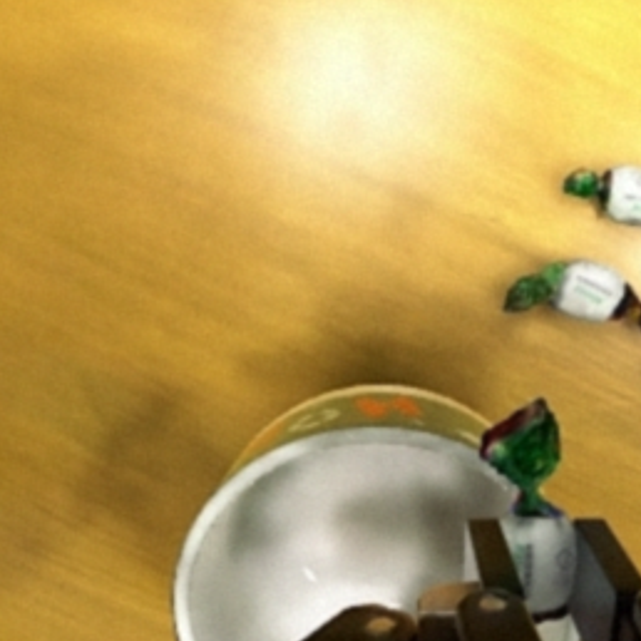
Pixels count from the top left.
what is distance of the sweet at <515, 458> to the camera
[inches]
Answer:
The camera is 6.0 inches from the sweet at <515, 458>.
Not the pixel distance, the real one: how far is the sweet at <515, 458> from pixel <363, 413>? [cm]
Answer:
Best guess: 7.1 centimetres.
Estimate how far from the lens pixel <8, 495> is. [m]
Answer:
Looks like 0.313 metres.
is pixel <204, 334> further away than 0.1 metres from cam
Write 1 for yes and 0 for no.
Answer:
1
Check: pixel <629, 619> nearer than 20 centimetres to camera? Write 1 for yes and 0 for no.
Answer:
1
